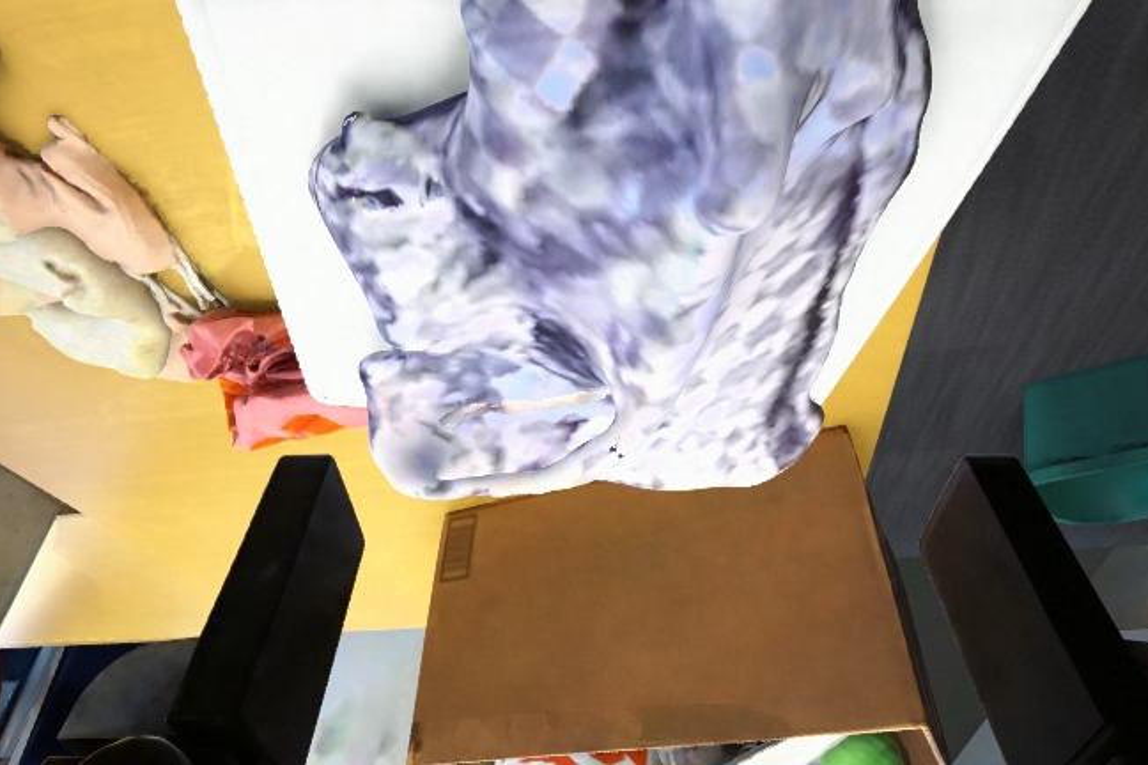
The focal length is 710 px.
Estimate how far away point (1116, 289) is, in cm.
157.2
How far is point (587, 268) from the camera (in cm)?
21.7
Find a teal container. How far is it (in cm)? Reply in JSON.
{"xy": [1118, 445], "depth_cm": 167.4}
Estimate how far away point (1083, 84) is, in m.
1.181
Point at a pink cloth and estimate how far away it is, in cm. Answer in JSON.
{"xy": [275, 413], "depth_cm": 53.9}
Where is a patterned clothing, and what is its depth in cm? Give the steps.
Location: (521, 280)
Edges: (338, 249), (862, 249)
Apparent size = 862 - 338 = 524 px
True size ≈ 18.8 cm
Distance from the camera = focal length × true size / apparent size = 710 × 18.8 / 524 = 25.5 cm
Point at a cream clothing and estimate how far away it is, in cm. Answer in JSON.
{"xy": [103, 307], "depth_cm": 48.7}
